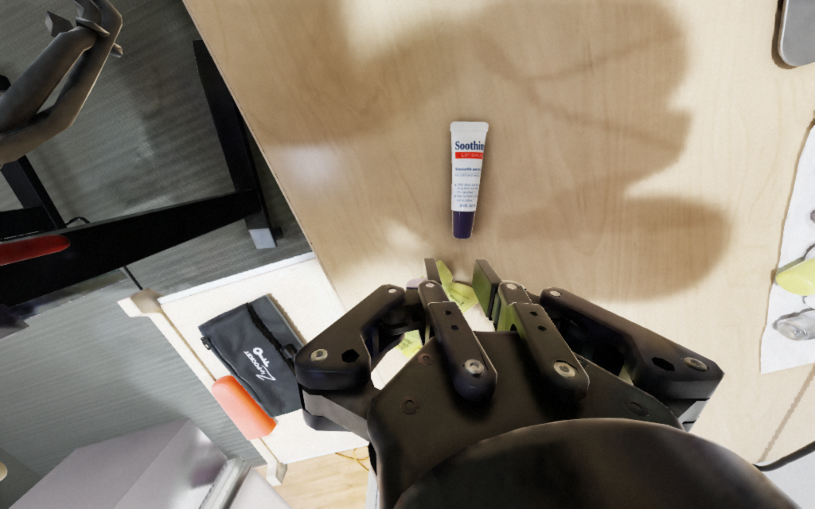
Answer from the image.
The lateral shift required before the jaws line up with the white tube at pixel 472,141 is 0.016 meters to the right.
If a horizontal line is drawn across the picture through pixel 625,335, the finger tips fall above it.
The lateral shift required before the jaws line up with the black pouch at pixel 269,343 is 0.210 meters to the left.
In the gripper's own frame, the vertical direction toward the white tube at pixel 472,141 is up.
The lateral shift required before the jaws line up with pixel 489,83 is 0.026 meters to the right.
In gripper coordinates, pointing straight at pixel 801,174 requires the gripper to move up.
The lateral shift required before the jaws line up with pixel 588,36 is 0.088 meters to the right.
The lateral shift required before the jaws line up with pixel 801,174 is 0.270 meters to the right.
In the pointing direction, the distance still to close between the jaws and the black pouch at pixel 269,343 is 0.108 meters.
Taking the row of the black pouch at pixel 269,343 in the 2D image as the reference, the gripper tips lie above it.
